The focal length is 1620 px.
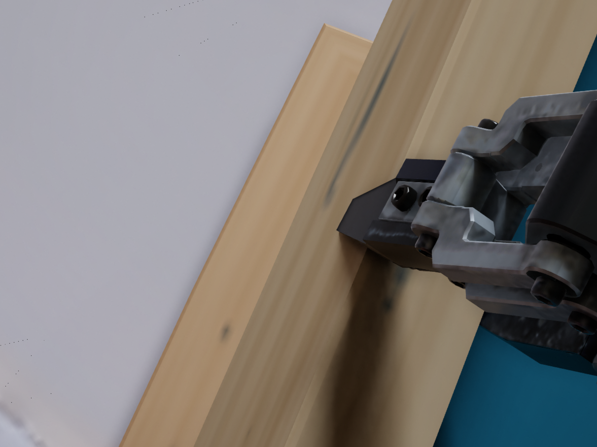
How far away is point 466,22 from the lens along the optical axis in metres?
0.38

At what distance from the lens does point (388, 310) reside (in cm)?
35.7

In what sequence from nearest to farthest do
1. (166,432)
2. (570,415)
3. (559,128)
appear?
(559,128) → (570,415) → (166,432)

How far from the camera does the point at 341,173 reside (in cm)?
38.6

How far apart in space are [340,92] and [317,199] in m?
0.24

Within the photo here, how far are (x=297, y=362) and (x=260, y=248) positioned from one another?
24.7 centimetres

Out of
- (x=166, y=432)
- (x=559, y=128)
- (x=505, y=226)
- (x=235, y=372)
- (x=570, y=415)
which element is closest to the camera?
(x=559, y=128)

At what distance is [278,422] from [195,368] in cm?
23.9

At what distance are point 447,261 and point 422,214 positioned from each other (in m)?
0.02

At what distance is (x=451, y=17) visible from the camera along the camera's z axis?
1.269 feet

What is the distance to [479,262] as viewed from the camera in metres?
0.28

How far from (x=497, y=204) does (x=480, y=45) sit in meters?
0.08

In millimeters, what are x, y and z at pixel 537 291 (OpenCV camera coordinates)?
(39, 11, 262)

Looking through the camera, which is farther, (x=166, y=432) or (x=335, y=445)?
(x=166, y=432)

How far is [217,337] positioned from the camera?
1.931 feet

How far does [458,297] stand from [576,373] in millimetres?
62

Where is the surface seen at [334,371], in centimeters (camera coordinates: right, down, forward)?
(0.8, 3.2, 34.8)

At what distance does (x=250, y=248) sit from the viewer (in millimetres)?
601

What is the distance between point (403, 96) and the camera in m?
0.38

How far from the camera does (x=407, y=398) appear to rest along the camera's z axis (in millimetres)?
356

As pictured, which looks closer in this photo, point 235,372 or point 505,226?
point 505,226

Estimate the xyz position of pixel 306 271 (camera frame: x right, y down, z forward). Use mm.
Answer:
(2, 11, 373)
